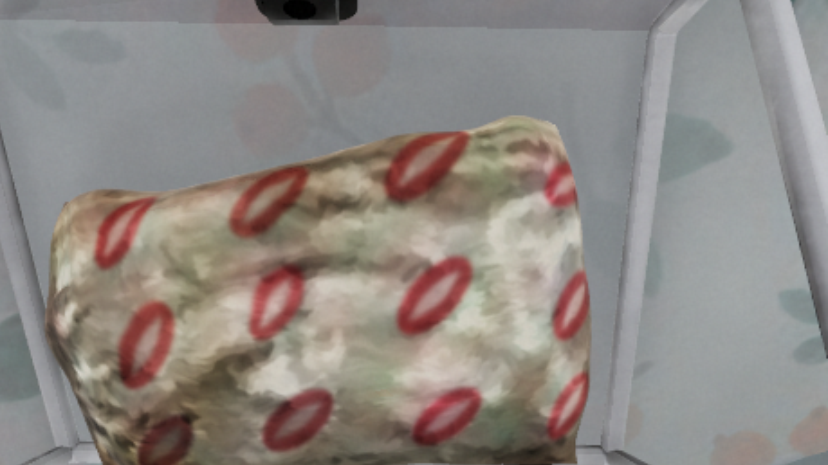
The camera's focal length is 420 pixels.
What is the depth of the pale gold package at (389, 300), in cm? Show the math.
Physical size ≈ 14.3 cm
Edges: (45, 324), (587, 287)
Size in pixels = sqrt((587 - 45)^2 + (324 - 287)^2) = 543 px
Depth = focal length * physical size / size in pixels = 420 * 14.3 / 543 = 11.1 cm
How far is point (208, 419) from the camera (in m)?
0.11
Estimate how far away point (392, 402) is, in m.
0.11
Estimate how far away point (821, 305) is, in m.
0.07
